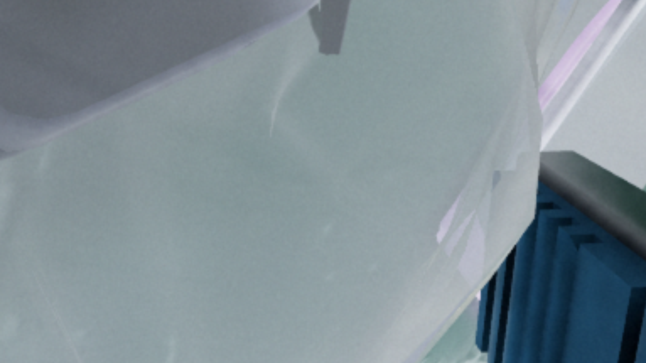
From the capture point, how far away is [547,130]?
297mm

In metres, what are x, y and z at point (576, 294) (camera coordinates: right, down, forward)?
(0.020, 0.009, 0.064)

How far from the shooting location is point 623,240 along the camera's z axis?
0.209 feet

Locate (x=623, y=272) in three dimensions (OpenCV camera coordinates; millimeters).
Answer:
(21, 7, 58)

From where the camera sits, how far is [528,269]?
7.5 cm

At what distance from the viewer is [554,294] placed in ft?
0.224

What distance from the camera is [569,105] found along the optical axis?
30.1 centimetres

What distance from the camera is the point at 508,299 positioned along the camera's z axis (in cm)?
8.0

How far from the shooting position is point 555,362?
6.9 cm

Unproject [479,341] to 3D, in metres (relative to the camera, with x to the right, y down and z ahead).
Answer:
(0.017, 0.018, 0.087)

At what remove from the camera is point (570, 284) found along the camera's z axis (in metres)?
0.066

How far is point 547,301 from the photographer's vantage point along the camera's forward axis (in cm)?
7.1
